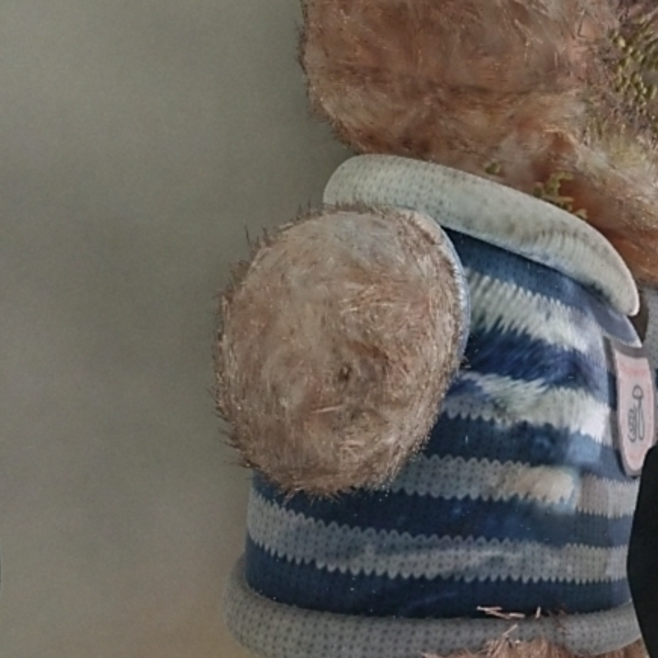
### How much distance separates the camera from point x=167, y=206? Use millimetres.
About 266 millimetres

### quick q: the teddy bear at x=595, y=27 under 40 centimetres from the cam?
Yes

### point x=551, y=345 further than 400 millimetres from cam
No

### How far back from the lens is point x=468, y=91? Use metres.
About 0.191 metres

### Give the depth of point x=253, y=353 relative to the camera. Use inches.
About 5.1 inches

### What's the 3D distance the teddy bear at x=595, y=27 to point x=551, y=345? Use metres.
About 0.063 metres

